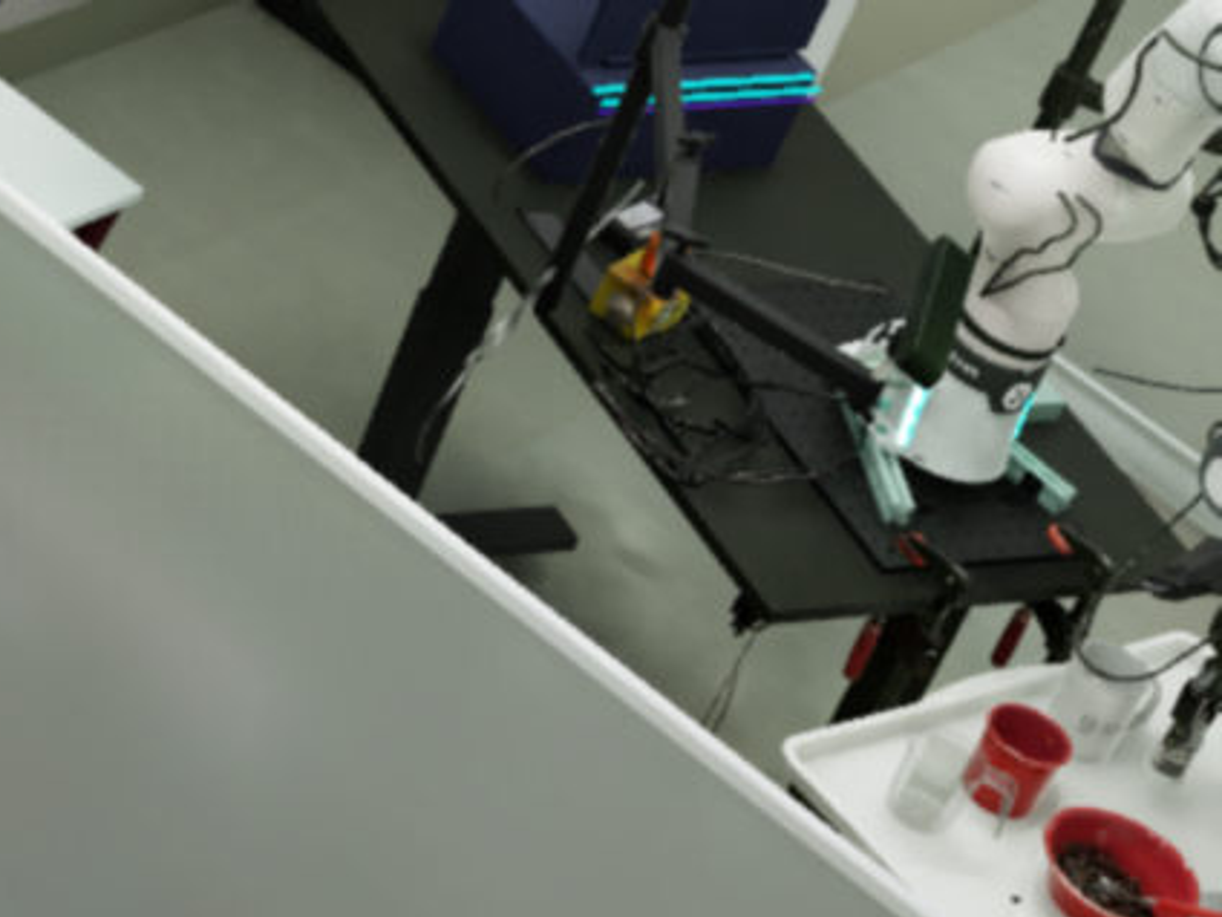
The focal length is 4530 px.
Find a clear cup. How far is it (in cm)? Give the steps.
Pixel: (940, 794)
Opposite edges: (944, 830), (964, 735)
Apparent span = √((964 − 944)² + (830 − 735)²) = 97 px
Physical span ≈ 9.5 cm
Depth = focal length × physical span / apparent span = 4530 × 9.5 / 97 = 443.7 cm
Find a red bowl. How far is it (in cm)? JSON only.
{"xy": [1142, 857], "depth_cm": 440.4}
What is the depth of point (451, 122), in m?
4.97
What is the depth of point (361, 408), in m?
5.94
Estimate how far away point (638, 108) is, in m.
4.59
